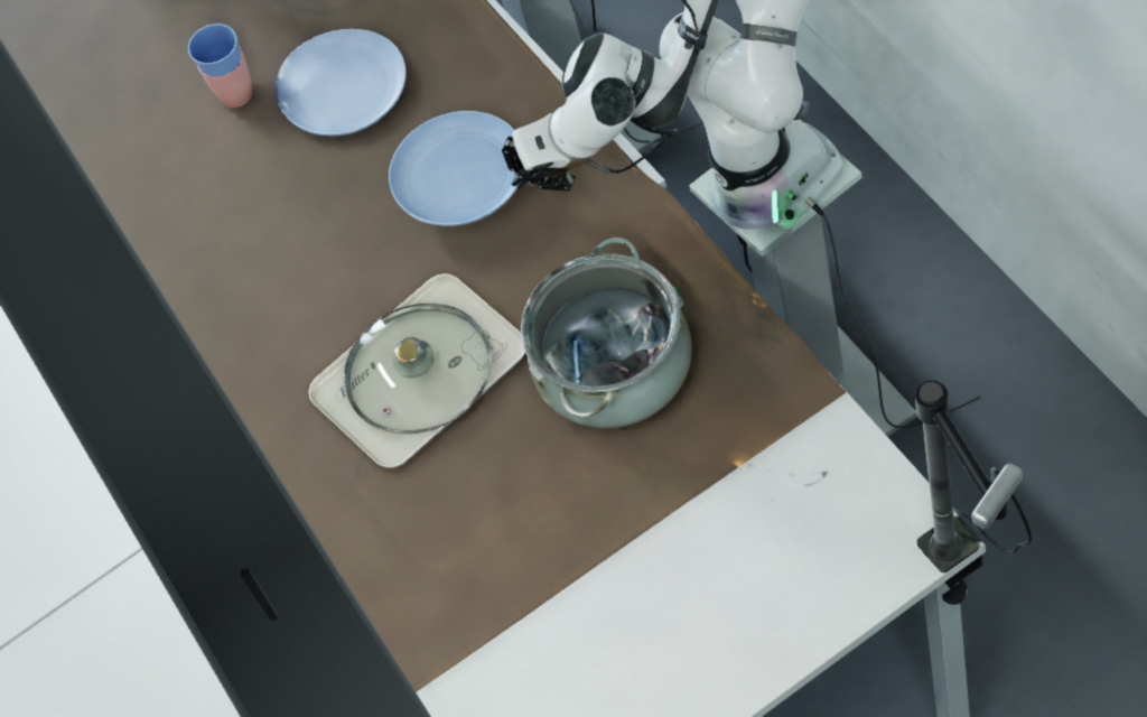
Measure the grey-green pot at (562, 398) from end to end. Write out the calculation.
Real size ≈ 26.7 cm
Edge pixels: (563, 265), (650, 415)
Apparent size = sqrt((650 - 563)^2 + (415 - 265)^2) = 173 px
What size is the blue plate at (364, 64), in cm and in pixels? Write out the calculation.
Real size ≈ 22.2 cm
Edge pixels: (282, 111), (400, 52)
Apparent size = sqrt((400 - 282)^2 + (111 - 52)^2) = 132 px
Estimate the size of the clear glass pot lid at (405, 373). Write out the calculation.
Real size ≈ 23.6 cm
Edge pixels: (349, 402), (485, 334)
Apparent size = sqrt((485 - 349)^2 + (402 - 334)^2) = 152 px
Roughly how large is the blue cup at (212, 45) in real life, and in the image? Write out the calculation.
Real size ≈ 8.9 cm
Edge pixels: (208, 25), (220, 76)
Apparent size = sqrt((220 - 208)^2 + (76 - 25)^2) = 52 px
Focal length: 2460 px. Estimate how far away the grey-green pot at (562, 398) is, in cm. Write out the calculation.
Depth = focal length * real size / apparent size = 2460 * 26.7 / 173 = 379.7 cm
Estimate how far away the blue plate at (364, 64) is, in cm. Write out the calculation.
Depth = focal length * real size / apparent size = 2460 * 22.2 / 132 = 413.7 cm
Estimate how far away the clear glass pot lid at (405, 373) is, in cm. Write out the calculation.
Depth = focal length * real size / apparent size = 2460 * 23.6 / 152 = 381.9 cm
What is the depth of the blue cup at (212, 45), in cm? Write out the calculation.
Depth = focal length * real size / apparent size = 2460 * 8.9 / 52 = 421.0 cm
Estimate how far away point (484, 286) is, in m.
3.906
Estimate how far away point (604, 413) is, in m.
3.662
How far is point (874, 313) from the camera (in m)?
4.632
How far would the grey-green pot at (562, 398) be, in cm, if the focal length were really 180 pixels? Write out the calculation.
Depth = focal length * real size / apparent size = 180 * 26.7 / 173 = 27.8 cm
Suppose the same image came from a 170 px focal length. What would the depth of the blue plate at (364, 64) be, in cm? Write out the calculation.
Depth = focal length * real size / apparent size = 170 * 22.2 / 132 = 28.6 cm
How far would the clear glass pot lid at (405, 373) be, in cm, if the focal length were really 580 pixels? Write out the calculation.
Depth = focal length * real size / apparent size = 580 * 23.6 / 152 = 90.1 cm
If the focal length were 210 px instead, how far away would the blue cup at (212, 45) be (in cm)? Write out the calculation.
Depth = focal length * real size / apparent size = 210 * 8.9 / 52 = 35.9 cm
